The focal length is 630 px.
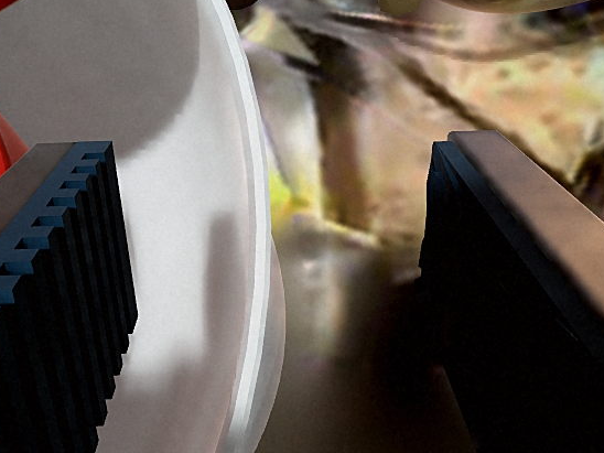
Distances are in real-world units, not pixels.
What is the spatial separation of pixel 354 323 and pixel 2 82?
14.4 centimetres

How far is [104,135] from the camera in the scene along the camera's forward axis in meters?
0.180

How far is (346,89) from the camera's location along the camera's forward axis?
0.793 ft

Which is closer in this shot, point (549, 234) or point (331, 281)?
point (549, 234)

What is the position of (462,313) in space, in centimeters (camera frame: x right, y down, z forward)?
(1.6, 0.9, 6.3)

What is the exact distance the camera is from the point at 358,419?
22.0cm

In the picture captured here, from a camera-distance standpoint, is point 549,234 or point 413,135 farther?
point 413,135

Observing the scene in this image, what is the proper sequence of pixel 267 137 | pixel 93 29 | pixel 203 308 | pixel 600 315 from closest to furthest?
pixel 600 315 → pixel 203 308 → pixel 93 29 → pixel 267 137

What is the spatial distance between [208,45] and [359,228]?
123 mm

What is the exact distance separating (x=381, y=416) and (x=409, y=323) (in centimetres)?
3.3

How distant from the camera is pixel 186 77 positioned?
15.3cm

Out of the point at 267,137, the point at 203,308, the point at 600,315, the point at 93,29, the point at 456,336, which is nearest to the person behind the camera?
the point at 600,315

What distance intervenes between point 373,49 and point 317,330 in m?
0.109

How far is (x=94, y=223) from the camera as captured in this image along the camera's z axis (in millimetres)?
64

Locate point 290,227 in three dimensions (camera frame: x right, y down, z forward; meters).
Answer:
(-0.004, 0.000, 0.240)

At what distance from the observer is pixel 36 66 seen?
0.625 feet

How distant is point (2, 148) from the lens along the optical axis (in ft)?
0.387

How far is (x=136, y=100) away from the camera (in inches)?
6.82

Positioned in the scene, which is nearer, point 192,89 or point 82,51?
point 192,89

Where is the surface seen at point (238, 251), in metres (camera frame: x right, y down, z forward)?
(-0.014, 0.005, 0.137)

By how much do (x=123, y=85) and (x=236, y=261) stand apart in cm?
6.9

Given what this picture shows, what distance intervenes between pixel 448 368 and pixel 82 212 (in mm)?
41

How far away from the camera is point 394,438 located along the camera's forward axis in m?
0.215
